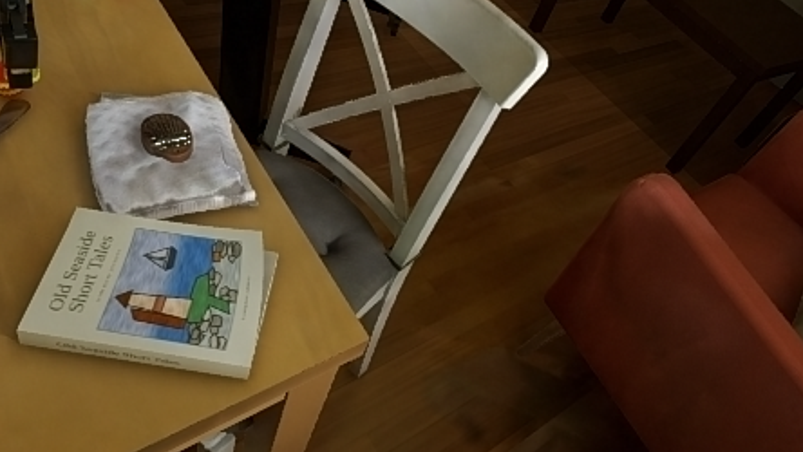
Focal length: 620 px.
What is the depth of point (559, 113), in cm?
232.8
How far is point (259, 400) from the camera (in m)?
0.584
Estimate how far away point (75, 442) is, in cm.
50.0
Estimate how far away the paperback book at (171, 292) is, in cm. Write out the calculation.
Physical size ~ 19.6 cm
Edge pixels: (45, 272), (265, 307)
Size in the image = sqrt((265 - 45)**2 + (307 - 272)**2) = 223 px
Depth = focal length * physical size / size in the image = 620 * 19.6 / 223 = 54.5 cm
